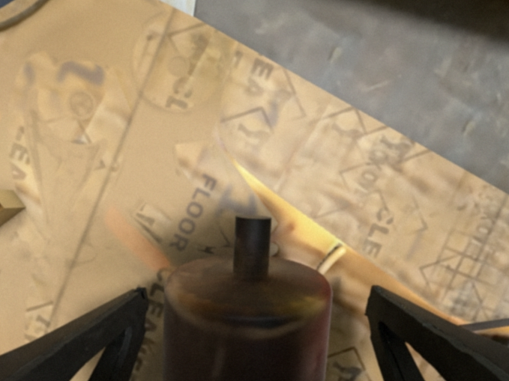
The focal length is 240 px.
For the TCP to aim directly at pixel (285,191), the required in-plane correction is 0.01 m right and 0.03 m up.
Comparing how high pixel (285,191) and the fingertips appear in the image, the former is higher.
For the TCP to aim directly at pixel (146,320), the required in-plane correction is 0.06 m left and 0.03 m down.
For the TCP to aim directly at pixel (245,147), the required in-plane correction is 0.01 m left and 0.05 m up.
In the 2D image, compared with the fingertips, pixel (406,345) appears lower.
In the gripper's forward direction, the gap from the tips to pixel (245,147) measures 0.05 m.
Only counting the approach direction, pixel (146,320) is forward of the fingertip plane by 0.02 m.
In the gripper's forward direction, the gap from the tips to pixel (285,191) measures 0.04 m.
